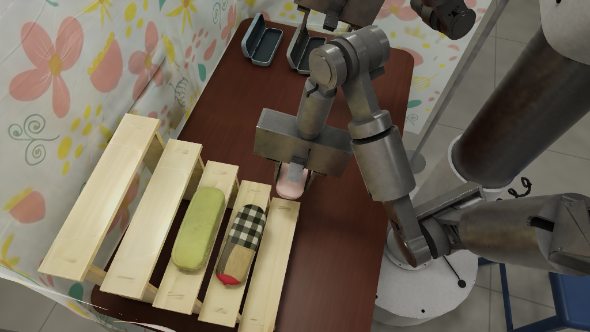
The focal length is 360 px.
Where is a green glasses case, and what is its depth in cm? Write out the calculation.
Pixel: (186, 246)
Opposite edges: (183, 269), (212, 187)
Span in the image = sqrt((212 - 183)**2 + (269 - 187)**2) = 87 px
Real span ~ 16.0 cm
Distance from the camera = focal length * real span / span in the image = 360 * 16.0 / 87 = 66.2 cm
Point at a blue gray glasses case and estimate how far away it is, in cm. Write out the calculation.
Pixel: (258, 43)
Opposite edges: (246, 32), (277, 47)
Span in the image = sqrt((277 - 246)**2 + (47 - 32)**2) = 34 px
Real span ~ 11.0 cm
Distance from the camera = focal length * real span / span in the image = 360 * 11.0 / 34 = 116.5 cm
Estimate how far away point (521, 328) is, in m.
1.206
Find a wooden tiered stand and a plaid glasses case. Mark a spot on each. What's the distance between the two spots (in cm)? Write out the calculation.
Wooden tiered stand: at (157, 214), depth ~ 63.3 cm
Plaid glasses case: at (249, 226), depth ~ 71.3 cm
Gap across the image ~ 15.6 cm
Depth gap = 71.3 - 63.3 = 8.0 cm
Straight-line distance = sqrt(gap across the image**2 + depth gap**2) = sqrt(15.6**2 + 8.0**2) = 17.5 cm
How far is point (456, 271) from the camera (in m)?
1.285
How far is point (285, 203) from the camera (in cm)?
84.4
